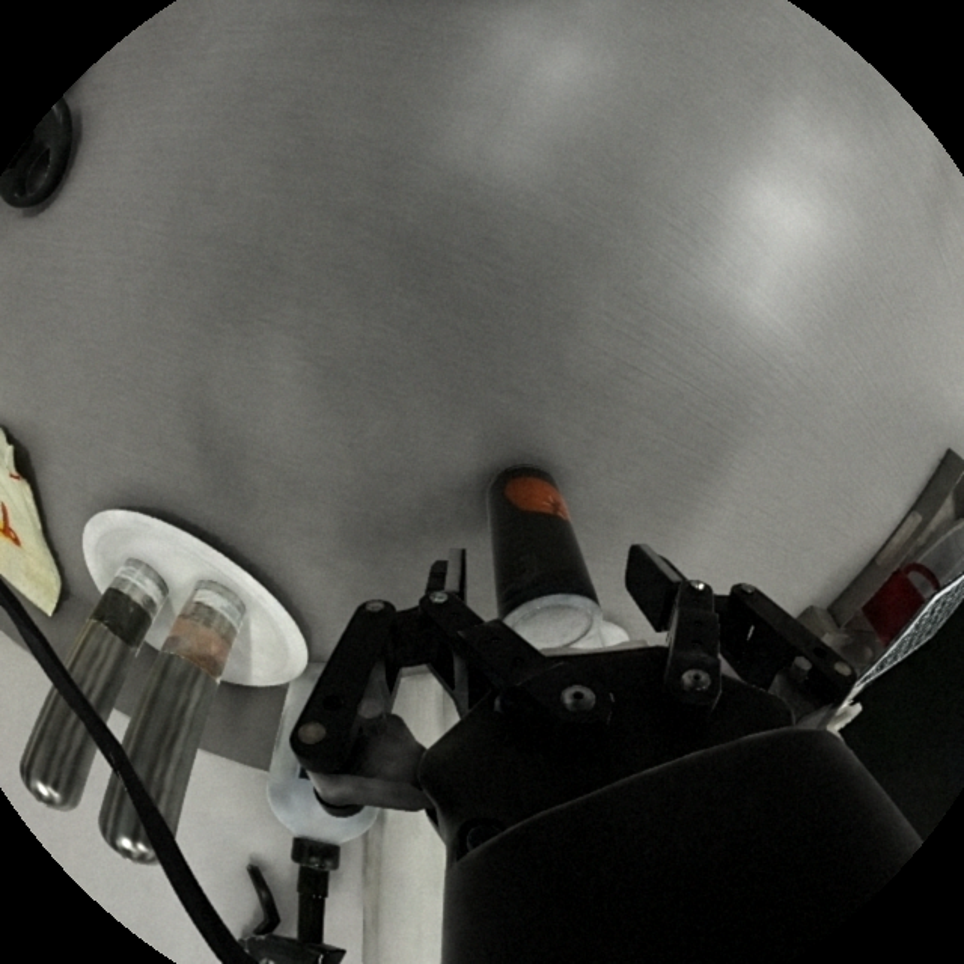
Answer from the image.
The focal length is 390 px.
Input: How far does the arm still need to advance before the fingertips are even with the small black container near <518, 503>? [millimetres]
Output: roughly 16mm
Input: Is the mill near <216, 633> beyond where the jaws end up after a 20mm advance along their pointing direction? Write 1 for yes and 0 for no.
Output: 1
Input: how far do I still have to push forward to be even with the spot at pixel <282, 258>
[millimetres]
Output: roughly 11mm
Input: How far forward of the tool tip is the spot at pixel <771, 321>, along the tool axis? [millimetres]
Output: roughly 23mm
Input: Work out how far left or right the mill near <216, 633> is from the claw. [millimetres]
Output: left by 216mm
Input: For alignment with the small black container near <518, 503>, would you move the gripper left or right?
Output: left
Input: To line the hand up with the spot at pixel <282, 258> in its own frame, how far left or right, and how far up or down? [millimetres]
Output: left by 116mm and up by 136mm
